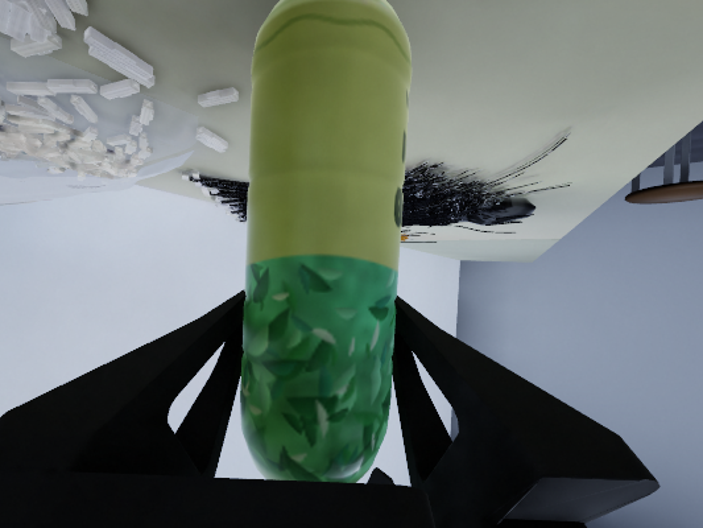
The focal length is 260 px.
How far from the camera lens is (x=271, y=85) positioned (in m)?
0.078

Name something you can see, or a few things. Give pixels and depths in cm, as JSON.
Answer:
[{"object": "white connector", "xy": [206, 99], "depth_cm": 16.1}, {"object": "tea bottle", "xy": [293, 401], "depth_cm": 7.8}]

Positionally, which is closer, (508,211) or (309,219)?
(309,219)

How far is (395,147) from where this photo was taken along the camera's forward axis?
87 millimetres

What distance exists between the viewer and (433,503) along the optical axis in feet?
0.239

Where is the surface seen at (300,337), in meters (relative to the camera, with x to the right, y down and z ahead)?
(-0.017, 0.022, 0.077)

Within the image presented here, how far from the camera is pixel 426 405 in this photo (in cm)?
9.4

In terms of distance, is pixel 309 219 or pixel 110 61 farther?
pixel 110 61

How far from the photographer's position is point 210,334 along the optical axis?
7.0 centimetres

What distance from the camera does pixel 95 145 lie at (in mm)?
224

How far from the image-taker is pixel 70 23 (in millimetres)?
103

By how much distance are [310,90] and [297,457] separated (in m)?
0.112

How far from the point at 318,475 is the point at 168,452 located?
0.157 feet

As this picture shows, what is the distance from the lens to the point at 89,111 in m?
0.171

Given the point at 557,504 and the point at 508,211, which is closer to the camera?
the point at 557,504

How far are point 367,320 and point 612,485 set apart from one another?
0.055 metres

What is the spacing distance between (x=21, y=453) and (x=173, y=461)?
3.2 cm

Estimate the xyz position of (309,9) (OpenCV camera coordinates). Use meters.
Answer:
(-0.014, -0.074, 0.073)
